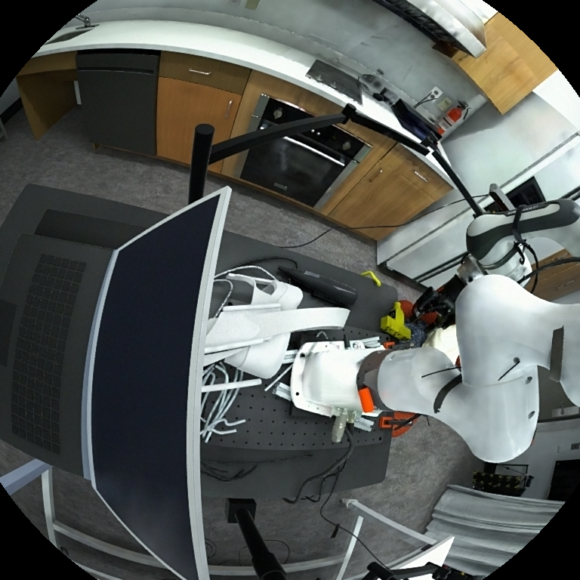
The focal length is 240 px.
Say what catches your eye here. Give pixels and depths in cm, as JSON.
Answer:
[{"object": "oven door", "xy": [284, 168], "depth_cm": 121.6}, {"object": "white vr headset", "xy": [244, 331], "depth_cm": 37.9}, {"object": "cabinet drawer", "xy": [415, 173], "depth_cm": 103.1}, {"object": "computer screen", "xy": [121, 405], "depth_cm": 18.0}, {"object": "yellow power strip", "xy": [392, 327], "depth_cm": 60.1}, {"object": "dishwasher door", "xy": [125, 91], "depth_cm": 74.2}]

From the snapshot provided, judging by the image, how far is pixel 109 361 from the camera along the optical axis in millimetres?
215

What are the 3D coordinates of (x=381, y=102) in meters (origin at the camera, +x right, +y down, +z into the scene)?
(0.520, -1.073, 1.006)

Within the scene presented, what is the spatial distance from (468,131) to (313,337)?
1.70m

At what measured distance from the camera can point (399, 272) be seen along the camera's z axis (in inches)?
66.89

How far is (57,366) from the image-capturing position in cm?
22.6

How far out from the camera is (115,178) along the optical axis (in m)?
1.18

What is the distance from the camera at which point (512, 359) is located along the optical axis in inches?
6.56

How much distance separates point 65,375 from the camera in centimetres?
23.0

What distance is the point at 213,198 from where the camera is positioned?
0.673 ft

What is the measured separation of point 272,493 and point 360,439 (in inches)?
9.90

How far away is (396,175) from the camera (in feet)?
3.68

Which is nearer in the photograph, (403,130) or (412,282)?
(403,130)

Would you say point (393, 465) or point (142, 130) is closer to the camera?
point (142, 130)

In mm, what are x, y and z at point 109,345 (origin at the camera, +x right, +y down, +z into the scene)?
(-218, 67, 227)

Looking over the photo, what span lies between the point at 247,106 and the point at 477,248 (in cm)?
112.5

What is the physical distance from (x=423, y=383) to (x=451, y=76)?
1.78 meters
